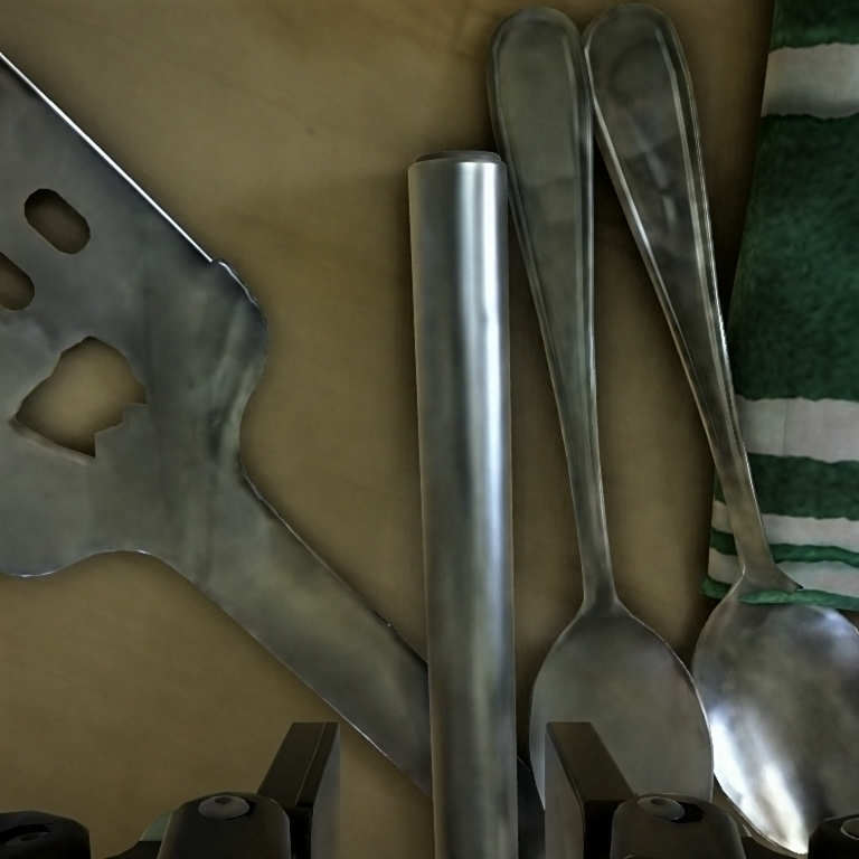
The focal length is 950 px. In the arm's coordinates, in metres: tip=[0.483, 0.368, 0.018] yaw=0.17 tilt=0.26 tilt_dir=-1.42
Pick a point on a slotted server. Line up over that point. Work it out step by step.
Slotted server: pixel (185, 453)
Where the gripper would land: (441, 624)
Gap right in the picture ≈ -0.056 m
Gap up in the picture ≈ 0.030 m
Picture right, in the arm's axes = (cos(yaw), sin(yaw)) = (cos(0.17), sin(0.17)) = (0.986, 0.169)
Picture up, in the arm's axes = (-sin(yaw), cos(yaw)) = (-0.169, 0.986)
Move = gap right * picture right + gap up * picture up = -0.056 * (0.986, 0.169) + 0.030 * (-0.169, 0.986) = (-0.060, 0.020) m
Target = tip + move = (0.483, 0.368) + (-0.060, 0.020) = (0.423, 0.388) m
Length of the move = sqrt((-0.060)^2 + 0.020^2) = 0.063 m
Lined up before moving (within 0.02 m)? 0.063 >= 0.02, so no
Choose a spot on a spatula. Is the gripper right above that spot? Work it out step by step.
Spatula: pixel (485, 795)
Where the gripper would land: (441, 624)
Gap right in the picture ≈ 0.009 m
Gap up in the picture ≈ -0.035 m
Picture right, in the arm's axes = (cos(yaw), sin(yaw)) = (cos(0.17), sin(0.17)) = (0.986, 0.169)
Picture up, in the arm's axes = (-sin(yaw), cos(yaw)) = (-0.169, 0.986)
Move = gap right * picture right + gap up * picture up = 0.009 * (0.986, 0.169) + (-0.035) * (-0.169, 0.986) = (0.015, -0.033) m
Target = tip + move = (0.483, 0.368) + (0.015, -0.033) = (0.498, 0.335) m
Length of the move = sqrt(0.015^2 + (-0.033)^2) = 0.036 m
Lined up (within 0.02 m)? 0.036 >= 0.02, so no
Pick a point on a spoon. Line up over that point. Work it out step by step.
Spoon: pixel (556, 153)
Where the gripper would land: (441, 624)
Gap right in the picture ≈ 0.023 m
Gap up in the picture ≈ 0.092 m
Picture right, in the arm's axes = (cos(yaw), sin(yaw)) = (cos(0.17), sin(0.17)) = (0.986, 0.169)
Picture up, in the arm's axes = (-sin(yaw), cos(yaw)) = (-0.169, 0.986)
Move = gap right * picture right + gap up * picture up = 0.023 * (0.986, 0.169) + 0.092 * (-0.169, 0.986) = (0.007, 0.095) m
Target = tip + move = (0.483, 0.368) + (0.007, 0.095) = (0.490, 0.463) m
Length of the move = sqrt(0.007^2 + 0.095^2) = 0.095 m
Lined up before moving (within 0.02 m)? 0.095 >= 0.02, so no
